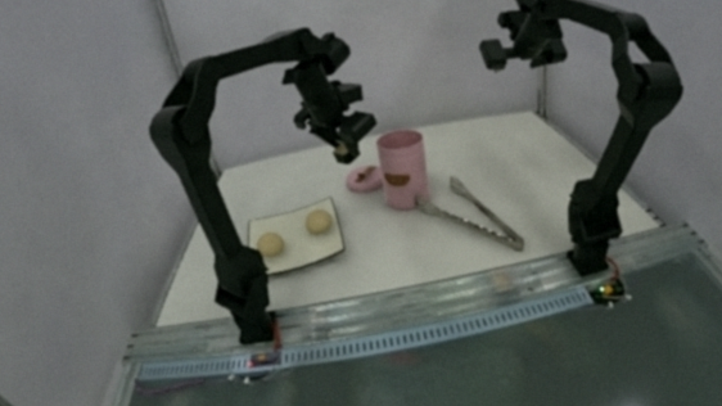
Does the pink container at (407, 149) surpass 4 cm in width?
Yes

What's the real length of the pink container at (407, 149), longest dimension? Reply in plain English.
Around 18.8 cm, longest side.

